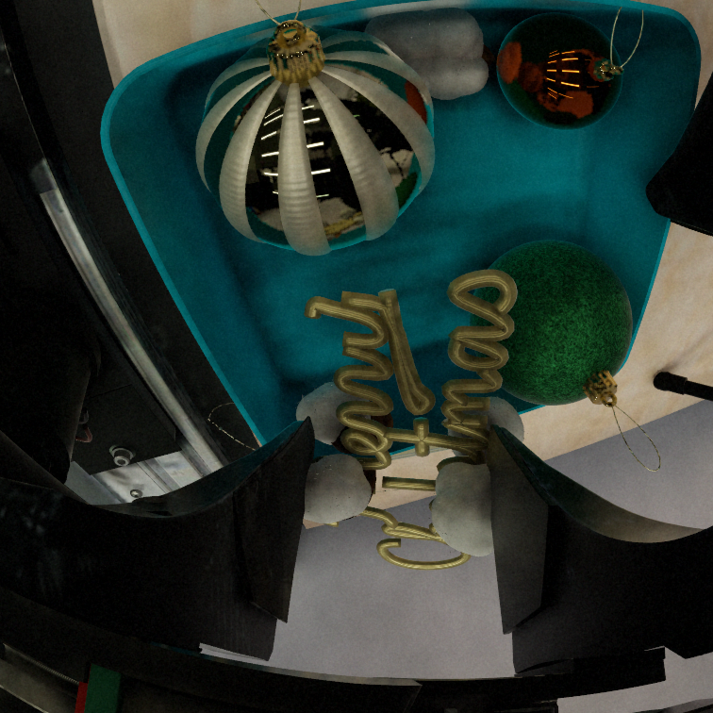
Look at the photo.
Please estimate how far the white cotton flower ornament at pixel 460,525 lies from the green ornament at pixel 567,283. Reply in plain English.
The 3D distance between the white cotton flower ornament at pixel 460,525 and the green ornament at pixel 567,283 comes to 9.8 cm.
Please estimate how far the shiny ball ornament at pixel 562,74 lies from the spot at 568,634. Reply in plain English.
The 3D distance between the shiny ball ornament at pixel 562,74 and the spot at 568,634 comes to 15.0 cm.
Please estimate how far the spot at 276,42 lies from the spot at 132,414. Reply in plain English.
The 3D distance between the spot at 276,42 and the spot at 132,414 comes to 19.6 cm.
